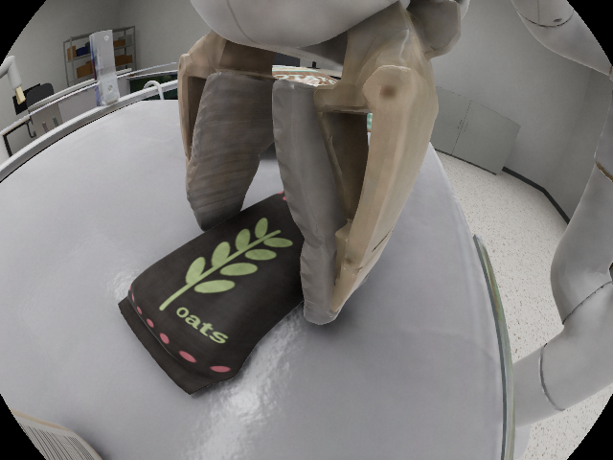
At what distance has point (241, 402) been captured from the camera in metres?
0.069

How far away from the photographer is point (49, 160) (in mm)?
194

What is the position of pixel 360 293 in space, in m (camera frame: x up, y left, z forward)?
(-0.031, -0.027, 0.113)

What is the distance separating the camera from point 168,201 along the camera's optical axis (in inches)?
5.88

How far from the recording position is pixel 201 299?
0.081 meters

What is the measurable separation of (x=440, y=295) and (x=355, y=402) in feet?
0.247

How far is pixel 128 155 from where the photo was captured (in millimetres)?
200

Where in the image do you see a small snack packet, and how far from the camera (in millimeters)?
(238, 286), 88 millimeters

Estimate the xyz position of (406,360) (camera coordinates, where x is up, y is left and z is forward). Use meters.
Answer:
(-0.057, -0.044, 0.087)

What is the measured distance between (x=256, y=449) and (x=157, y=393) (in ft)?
0.140

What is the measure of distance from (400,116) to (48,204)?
10.87 inches

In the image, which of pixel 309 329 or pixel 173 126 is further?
pixel 173 126

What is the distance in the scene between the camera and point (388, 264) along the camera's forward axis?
130 mm

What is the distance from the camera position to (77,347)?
6.5 centimetres

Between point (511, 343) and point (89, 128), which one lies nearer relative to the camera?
point (89, 128)

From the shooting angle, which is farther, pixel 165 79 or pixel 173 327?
pixel 165 79

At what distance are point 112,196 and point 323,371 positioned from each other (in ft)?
0.633

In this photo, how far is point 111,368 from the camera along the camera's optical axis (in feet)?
0.213
